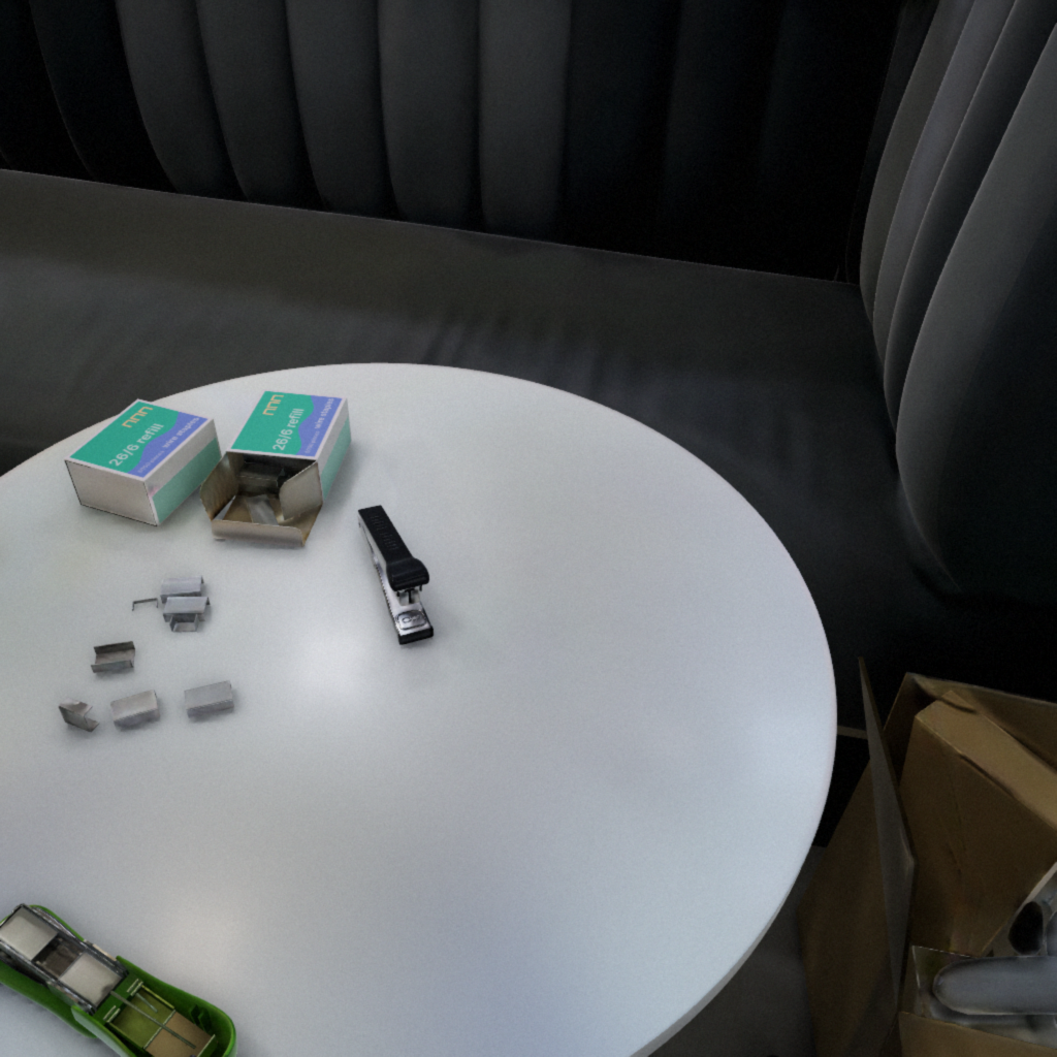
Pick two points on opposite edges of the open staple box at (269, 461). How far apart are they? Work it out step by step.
Real span ≈ 6.2 cm
Edges: (229, 444), (330, 489)
Apparent span = √((330 − 229)² + (489 − 444)²) = 111 px
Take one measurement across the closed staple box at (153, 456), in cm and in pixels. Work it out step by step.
Real span ≈ 8.3 cm
Edges: (91, 507), (205, 416)
Apparent span = √((205 − 91)² + (507 − 416)²) = 146 px
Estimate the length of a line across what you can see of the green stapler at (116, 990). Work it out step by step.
Real span ≈ 2.9 cm
Edges: (89, 1038), (133, 963)
Apparent span = √((133 − 89)² + (1038 − 963)²) = 87 px
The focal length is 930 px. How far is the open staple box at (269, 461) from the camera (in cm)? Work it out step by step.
Depth = focal length × real span / apparent span = 930 × 6.2 / 111 = 51.9 cm
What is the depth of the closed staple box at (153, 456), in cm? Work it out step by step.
Depth = focal length × real span / apparent span = 930 × 8.3 / 146 = 52.9 cm
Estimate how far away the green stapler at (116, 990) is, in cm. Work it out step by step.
Depth = focal length × real span / apparent span = 930 × 2.9 / 87 = 31.0 cm
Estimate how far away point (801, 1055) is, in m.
0.825
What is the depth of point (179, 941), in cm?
35.1
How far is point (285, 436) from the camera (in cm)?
54.0
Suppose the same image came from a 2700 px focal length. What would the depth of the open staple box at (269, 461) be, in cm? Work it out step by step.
Depth = focal length × real span / apparent span = 2700 × 6.2 / 111 = 150.8 cm
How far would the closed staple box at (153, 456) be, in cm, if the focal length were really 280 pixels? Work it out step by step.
Depth = focal length × real span / apparent span = 280 × 8.3 / 146 = 15.9 cm
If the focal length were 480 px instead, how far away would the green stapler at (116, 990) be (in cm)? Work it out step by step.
Depth = focal length × real span / apparent span = 480 × 2.9 / 87 = 16.0 cm
